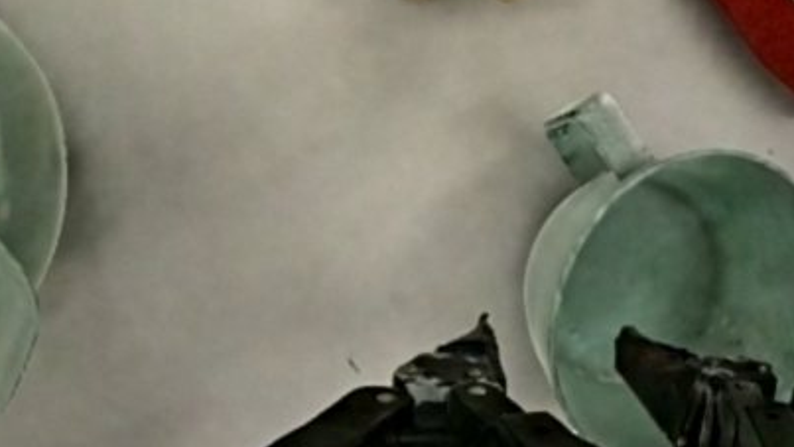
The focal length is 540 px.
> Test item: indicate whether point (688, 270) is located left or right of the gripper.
Right
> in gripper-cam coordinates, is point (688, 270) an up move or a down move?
Up
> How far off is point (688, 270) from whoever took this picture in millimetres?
263 mm
